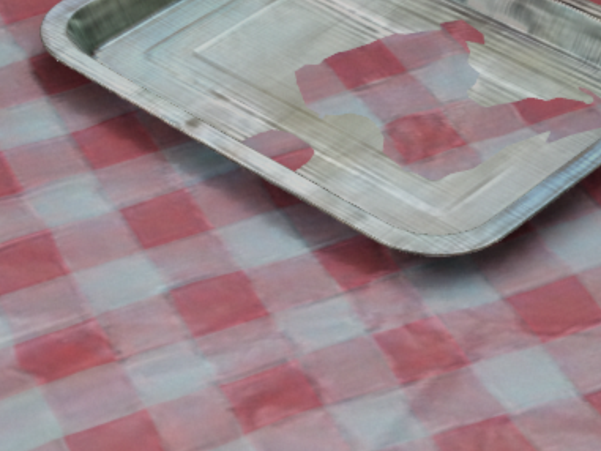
Need depth of the point at column 264, row 19 from the camera. (in cm) Number only. -> 98.2
Need depth of the point at column 108, row 32 from the camera. (in cm) Number only. -> 97.1
Need depth of the point at column 450, row 249 from the camera. (in cm) Number only. -> 82.4
Need depth of the point at column 488, row 178 from the camera. (in cm) Number only. -> 88.4
